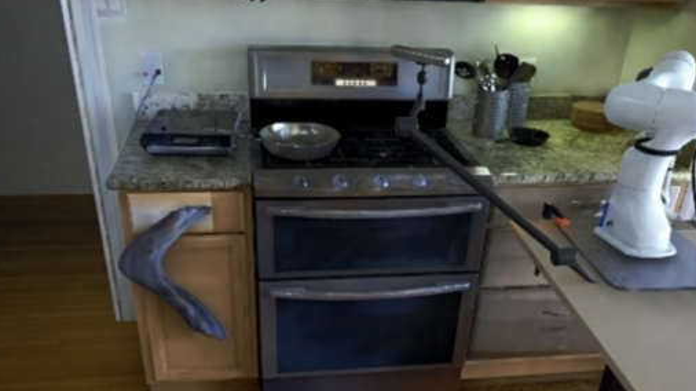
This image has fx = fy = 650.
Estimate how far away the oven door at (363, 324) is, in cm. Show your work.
Physical span ≈ 75.5 cm
Edge pixels: (260, 328), (471, 320)
Span in pixels = sqrt((471 - 260)^2 + (328 - 320)^2) = 211 px
Depth = focal length * physical span / span in pixels = 650 * 75.5 / 211 = 232.6 cm
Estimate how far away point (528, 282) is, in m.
2.40
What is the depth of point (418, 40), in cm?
251.9
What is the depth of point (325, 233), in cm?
209.2
